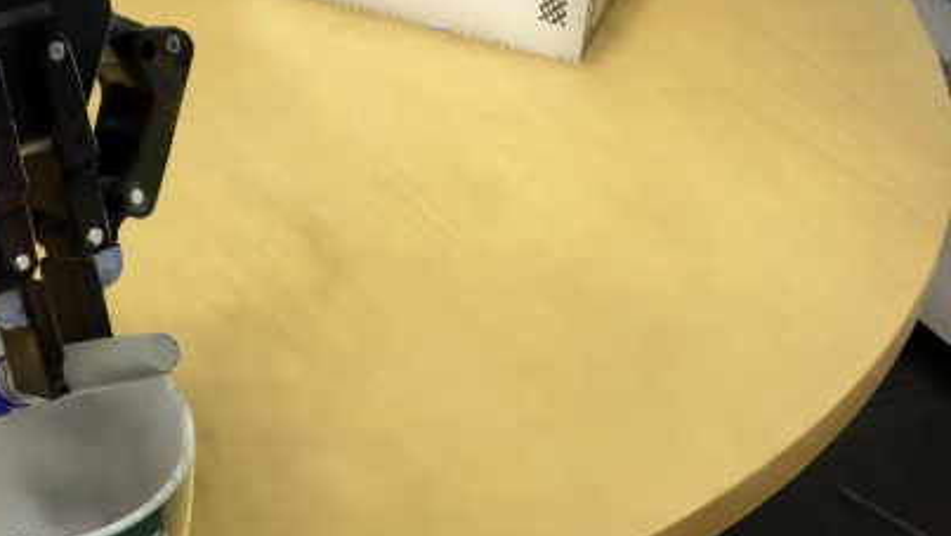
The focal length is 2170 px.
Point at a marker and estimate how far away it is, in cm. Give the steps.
Pixel: (116, 355)
Edges: (116, 335), (126, 384)
Size in the image = sqrt((126 - 116)**2 + (384 - 335)**2) = 50 px
True size ~ 1.5 cm
Distance = focal length * true size / size in the image = 2170 * 1.5 / 50 = 65.1 cm
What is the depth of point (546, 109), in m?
1.084
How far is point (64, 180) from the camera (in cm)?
64.1
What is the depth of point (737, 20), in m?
1.177
